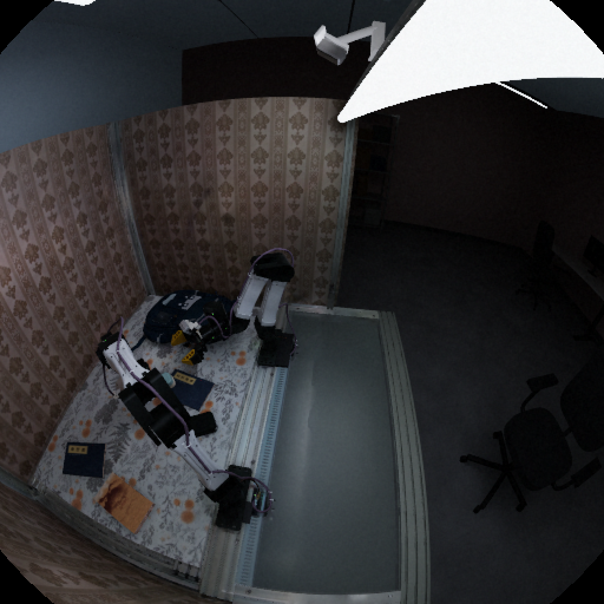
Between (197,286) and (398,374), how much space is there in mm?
1057

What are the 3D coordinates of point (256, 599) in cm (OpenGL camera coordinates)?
(-11.4, -74.9, -36.8)

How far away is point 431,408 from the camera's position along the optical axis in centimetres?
167.0

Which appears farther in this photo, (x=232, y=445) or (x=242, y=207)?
(x=242, y=207)

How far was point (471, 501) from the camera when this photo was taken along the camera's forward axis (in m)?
1.087

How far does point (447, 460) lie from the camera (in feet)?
4.399

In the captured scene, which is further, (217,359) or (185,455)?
(217,359)

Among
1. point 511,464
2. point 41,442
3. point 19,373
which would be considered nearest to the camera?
point 19,373

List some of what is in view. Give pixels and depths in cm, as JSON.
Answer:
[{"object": "dark blue book", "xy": [93, 455], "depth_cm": 60.9}]

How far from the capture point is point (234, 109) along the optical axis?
0.810 meters

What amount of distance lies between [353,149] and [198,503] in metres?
1.274

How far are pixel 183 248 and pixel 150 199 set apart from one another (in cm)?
29.3

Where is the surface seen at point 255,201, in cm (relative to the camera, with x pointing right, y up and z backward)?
(-19.1, 41.3, -103.9)

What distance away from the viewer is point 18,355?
532 mm

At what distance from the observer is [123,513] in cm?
48.3

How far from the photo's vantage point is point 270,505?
1.921 ft

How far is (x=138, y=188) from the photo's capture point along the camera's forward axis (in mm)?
1030

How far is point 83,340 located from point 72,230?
1.517 feet
